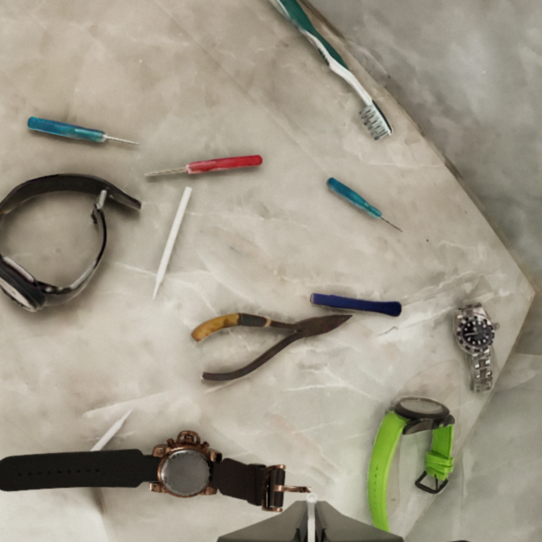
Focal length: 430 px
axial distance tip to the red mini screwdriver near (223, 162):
10.7cm
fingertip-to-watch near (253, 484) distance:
8.7cm
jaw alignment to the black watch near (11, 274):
15.8cm to the left; 10.4cm up
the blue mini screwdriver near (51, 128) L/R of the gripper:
left
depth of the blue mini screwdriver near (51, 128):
22.9cm
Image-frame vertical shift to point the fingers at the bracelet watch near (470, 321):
up
